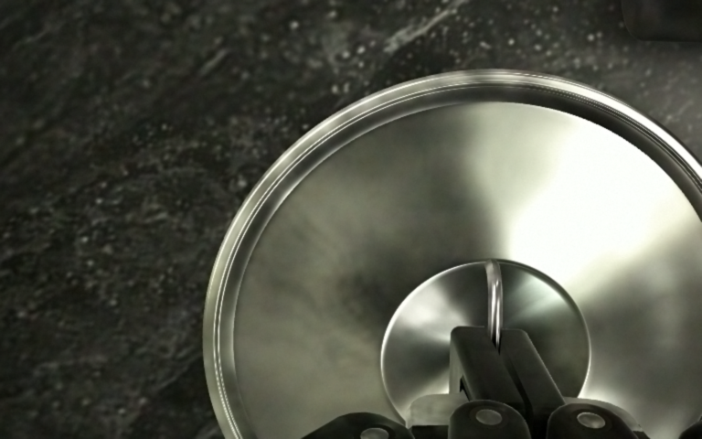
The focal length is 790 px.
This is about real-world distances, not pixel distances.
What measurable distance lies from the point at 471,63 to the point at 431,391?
5.46 inches

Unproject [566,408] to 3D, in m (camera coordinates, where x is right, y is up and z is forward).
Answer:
(0.034, -0.030, 0.125)

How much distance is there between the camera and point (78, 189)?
0.294m

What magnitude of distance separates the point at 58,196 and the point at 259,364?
154mm

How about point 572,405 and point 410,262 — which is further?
point 410,262

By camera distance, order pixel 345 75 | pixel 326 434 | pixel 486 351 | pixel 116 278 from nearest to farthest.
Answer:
1. pixel 326 434
2. pixel 486 351
3. pixel 345 75
4. pixel 116 278

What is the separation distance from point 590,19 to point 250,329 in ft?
0.556

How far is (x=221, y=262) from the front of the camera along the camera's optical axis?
0.168 m

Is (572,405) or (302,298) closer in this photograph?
(572,405)

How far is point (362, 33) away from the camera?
27.6 centimetres

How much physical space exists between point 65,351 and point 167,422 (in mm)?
49

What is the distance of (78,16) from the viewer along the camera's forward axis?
0.280 metres

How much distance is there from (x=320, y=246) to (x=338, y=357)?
2.5 centimetres

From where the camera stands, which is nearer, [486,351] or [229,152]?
[486,351]

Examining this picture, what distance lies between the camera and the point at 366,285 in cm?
16.7

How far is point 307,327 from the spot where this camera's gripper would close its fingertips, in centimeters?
3.9

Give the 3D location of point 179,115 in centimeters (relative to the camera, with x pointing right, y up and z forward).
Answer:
(-6.2, 3.7, 28.6)

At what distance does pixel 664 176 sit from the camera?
0.545ft

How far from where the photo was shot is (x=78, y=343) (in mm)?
308

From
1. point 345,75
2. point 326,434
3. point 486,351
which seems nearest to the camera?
point 326,434

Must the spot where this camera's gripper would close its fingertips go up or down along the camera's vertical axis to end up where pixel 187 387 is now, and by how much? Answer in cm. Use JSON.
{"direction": "down", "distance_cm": 3.4}

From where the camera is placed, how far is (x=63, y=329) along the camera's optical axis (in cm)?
30.7

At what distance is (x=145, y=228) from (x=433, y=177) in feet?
0.535

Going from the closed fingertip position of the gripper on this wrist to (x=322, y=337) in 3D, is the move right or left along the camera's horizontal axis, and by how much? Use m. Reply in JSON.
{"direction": "left", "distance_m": 0.035}

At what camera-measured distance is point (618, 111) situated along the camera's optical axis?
161 millimetres

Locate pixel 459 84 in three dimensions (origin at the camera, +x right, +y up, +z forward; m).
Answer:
(0.022, 0.027, 0.159)

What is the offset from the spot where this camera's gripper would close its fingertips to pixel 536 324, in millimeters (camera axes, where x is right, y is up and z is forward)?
(12, 9, 3)
